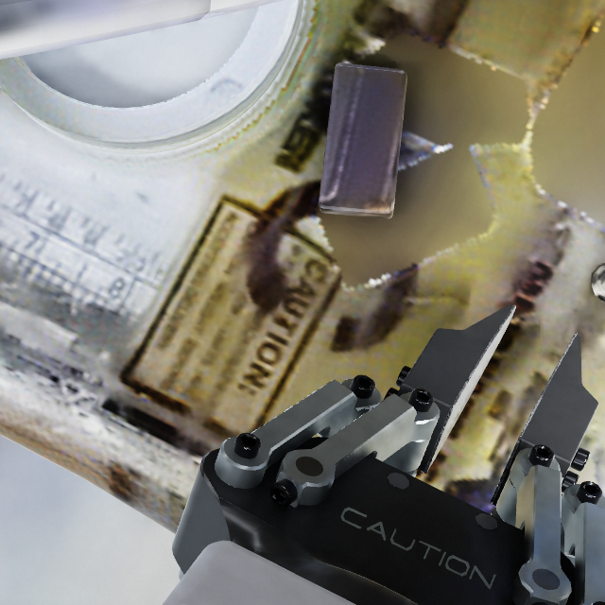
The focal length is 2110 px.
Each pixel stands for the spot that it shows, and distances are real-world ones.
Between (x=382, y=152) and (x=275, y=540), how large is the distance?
15.7 cm

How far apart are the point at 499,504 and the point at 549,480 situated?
2.5cm

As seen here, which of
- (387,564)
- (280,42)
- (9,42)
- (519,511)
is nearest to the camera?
(9,42)

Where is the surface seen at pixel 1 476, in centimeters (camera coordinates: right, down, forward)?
(-9.3, 5.4, 64.9)

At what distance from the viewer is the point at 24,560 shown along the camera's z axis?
0.639 meters

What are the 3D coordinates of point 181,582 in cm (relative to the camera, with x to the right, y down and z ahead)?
(-1.6, 3.8, 28.3)

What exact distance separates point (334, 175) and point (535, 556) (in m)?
0.153

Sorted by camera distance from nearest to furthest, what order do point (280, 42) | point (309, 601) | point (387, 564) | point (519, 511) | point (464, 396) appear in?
point (309, 601)
point (387, 564)
point (519, 511)
point (464, 396)
point (280, 42)

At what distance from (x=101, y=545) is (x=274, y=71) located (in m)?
0.166

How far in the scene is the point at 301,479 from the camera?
0.419 metres

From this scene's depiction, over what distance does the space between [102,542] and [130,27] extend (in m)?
0.469

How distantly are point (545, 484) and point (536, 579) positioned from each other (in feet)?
0.098

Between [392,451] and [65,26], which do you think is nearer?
[65,26]

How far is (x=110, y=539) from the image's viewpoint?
63.3 cm

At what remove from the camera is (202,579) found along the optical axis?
0.282 m

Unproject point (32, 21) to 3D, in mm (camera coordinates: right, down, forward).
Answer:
(-22, -23, 170)

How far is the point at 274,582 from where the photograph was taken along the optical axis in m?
0.287

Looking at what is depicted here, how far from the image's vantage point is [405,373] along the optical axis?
485 mm

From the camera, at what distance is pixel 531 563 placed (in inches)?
16.46

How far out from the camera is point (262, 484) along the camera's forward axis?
424mm

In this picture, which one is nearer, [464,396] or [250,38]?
[464,396]

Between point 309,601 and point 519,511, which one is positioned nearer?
point 309,601

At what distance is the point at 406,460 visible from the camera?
1.525ft
